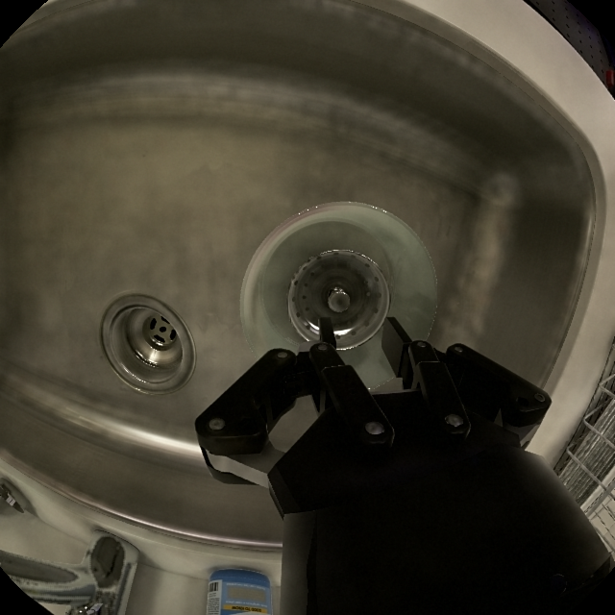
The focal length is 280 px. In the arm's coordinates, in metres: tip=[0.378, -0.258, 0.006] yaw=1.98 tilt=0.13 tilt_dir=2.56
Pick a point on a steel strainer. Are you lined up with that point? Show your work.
Steel strainer: pixel (335, 294)
Going straight down, the gripper lands at: (341, 310)
Gap right in the image ≈ -0.005 m
Gap up in the image ≈ 0.013 m
Image right, in the arm's axes = (cos(yaw), sin(yaw)) = (cos(1.98), sin(1.98)) = (-0.398, 0.917)
Image up, in the arm's axes = (-sin(yaw), cos(yaw)) = (-0.917, -0.398)
Move = gap right · image right + gap up · image up = -0.005 · (-0.398, 0.917) + 0.013 · (-0.917, -0.398) = (-0.010, -0.010) m
Target = tip + move = (0.378, -0.258) + (-0.010, -0.010) = (0.368, -0.268) m
Length of the move = √((-0.010)² + (-0.010)²) = 0.014 m
Lined up (within 0.02 m)? 0.014 < 0.02, so yes
